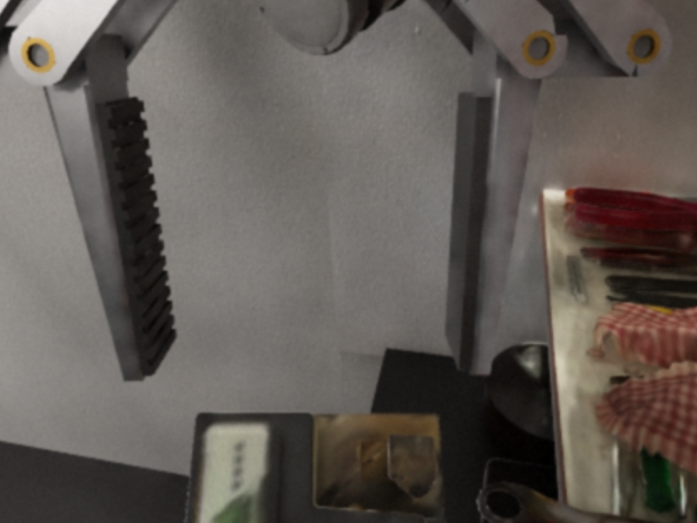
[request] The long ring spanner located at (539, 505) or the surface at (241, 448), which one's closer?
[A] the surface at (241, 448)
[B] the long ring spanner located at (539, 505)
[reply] [A]
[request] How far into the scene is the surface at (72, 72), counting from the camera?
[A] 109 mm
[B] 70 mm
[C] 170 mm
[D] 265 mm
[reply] [A]
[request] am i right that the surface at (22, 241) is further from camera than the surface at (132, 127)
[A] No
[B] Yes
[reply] [B]
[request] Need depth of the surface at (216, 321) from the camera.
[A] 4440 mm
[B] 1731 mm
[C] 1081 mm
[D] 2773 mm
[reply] [C]
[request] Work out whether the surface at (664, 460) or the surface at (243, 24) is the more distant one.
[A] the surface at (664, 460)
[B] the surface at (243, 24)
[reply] [B]
